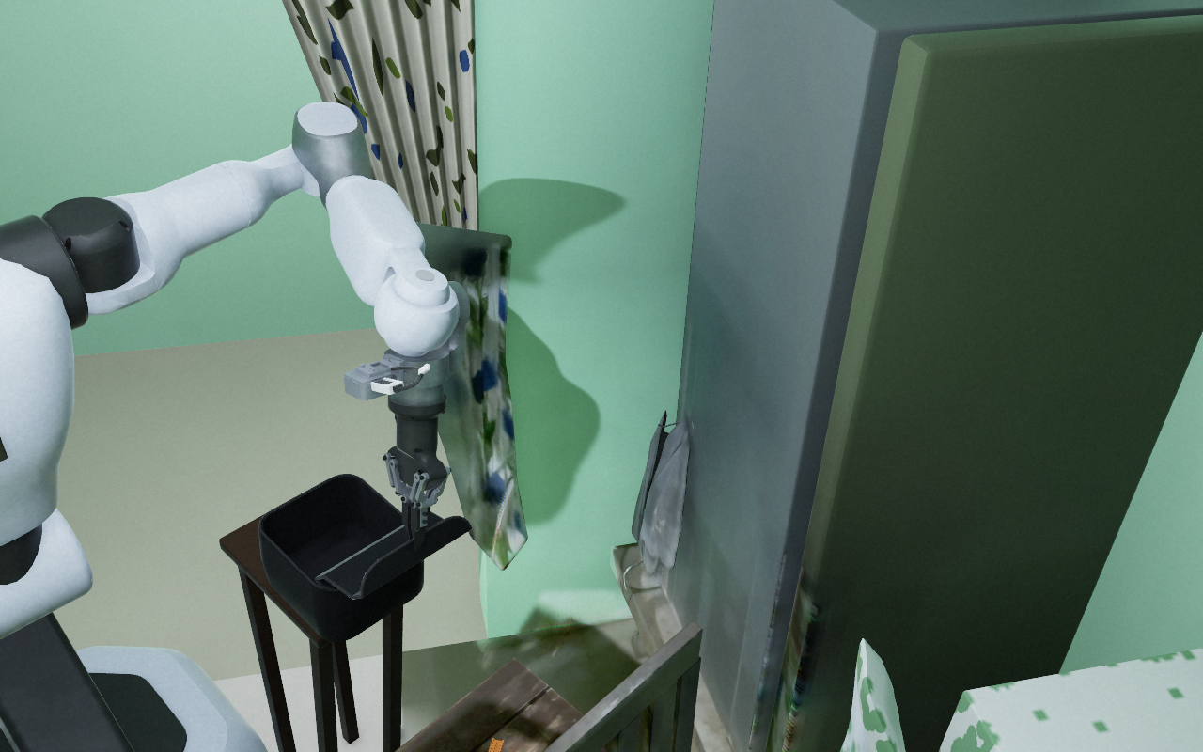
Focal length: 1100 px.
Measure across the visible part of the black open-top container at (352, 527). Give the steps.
Actual size ≈ 21.6 cm
Edge pixels: (323, 482), (403, 605)
Size in pixels = sqrt((403 - 323)^2 + (605 - 482)^2) = 147 px
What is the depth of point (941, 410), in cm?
136.6
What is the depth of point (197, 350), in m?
3.100
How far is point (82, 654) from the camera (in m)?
1.929
